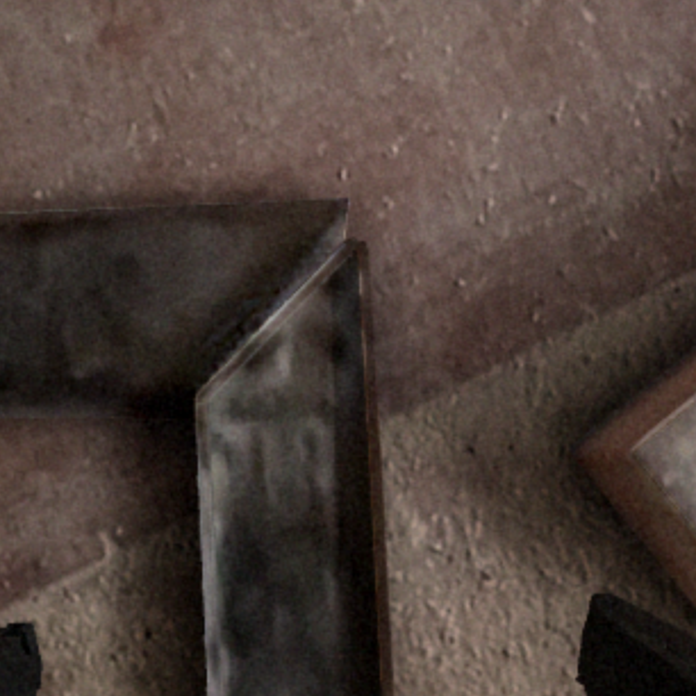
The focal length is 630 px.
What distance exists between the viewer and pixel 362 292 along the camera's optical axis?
0.429 feet

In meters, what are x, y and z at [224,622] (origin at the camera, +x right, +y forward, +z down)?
(-0.027, 0.128, 0.058)

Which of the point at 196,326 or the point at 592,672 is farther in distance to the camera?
the point at 196,326

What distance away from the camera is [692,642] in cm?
7.4

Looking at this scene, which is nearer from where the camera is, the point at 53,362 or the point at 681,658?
the point at 681,658

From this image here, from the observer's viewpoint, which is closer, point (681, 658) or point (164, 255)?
point (681, 658)

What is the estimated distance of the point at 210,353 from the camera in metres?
0.14

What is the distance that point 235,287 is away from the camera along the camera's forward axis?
0.14 m

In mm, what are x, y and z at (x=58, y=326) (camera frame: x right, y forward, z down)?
(-64, 135, -5)

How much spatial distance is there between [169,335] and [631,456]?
0.310ft

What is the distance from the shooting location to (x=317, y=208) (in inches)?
5.48

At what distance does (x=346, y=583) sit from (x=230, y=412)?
44 mm

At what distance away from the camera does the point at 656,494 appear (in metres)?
0.12

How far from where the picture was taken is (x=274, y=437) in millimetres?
132

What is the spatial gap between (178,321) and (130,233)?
0.073 feet

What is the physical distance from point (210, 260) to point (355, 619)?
0.08m

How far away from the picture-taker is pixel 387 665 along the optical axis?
12.4cm

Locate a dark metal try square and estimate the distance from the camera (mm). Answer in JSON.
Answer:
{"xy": [44, 290], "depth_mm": 135}
